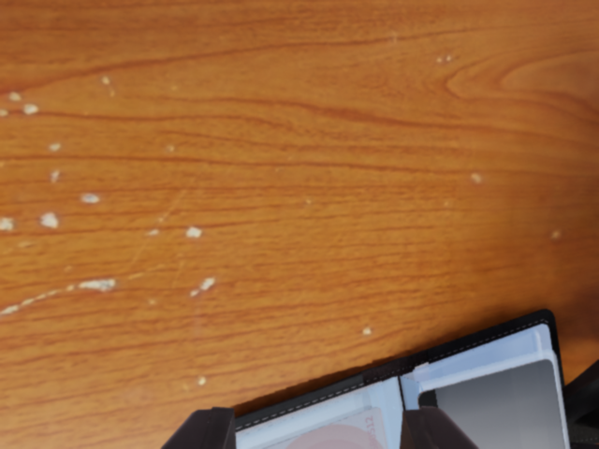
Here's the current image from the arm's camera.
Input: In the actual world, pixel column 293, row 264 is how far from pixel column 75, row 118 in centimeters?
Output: 8.7 cm
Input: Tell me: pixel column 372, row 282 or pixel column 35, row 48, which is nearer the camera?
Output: pixel column 35, row 48
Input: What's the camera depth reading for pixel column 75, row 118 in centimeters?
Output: 21.5 cm
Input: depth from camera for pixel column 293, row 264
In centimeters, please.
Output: 24.6 cm
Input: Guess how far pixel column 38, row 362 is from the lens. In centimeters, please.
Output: 21.3 cm
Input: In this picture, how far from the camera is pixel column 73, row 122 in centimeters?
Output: 21.5 cm
